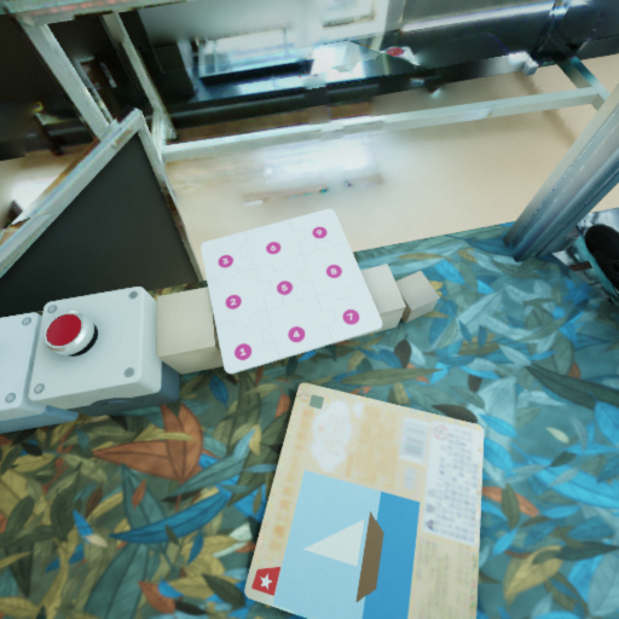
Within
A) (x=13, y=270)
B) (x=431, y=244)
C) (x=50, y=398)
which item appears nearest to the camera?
(x=50, y=398)

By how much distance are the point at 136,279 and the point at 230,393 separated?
0.655m

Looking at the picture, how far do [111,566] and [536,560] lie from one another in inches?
11.44

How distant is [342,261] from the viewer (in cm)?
28.2

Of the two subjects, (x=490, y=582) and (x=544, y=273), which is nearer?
(x=490, y=582)

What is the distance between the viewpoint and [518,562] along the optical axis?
0.768 feet

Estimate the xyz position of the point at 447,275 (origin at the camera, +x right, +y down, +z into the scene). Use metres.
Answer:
(0.131, -0.033, 0.332)

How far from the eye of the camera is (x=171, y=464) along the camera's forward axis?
26.7 cm

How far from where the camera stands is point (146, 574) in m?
0.241

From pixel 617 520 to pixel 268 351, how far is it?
0.881 ft

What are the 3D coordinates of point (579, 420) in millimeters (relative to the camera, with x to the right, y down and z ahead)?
(207, 85, 268)

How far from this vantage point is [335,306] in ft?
0.869

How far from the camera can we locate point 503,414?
10.85 inches

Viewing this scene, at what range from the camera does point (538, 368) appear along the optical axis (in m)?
0.288

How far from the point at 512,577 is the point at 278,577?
15.4 centimetres

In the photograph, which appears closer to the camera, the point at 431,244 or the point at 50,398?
the point at 50,398

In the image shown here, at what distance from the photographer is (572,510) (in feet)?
0.805

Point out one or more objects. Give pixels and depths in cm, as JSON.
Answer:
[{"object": "sailboat puzzle board", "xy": [333, 534], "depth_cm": 24.1}, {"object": "beige block", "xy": [189, 339], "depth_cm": 26.2}, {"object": "grey red button box", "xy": [94, 334], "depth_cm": 24.2}, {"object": "white numbered puzzle board", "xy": [273, 285], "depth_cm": 27.5}]
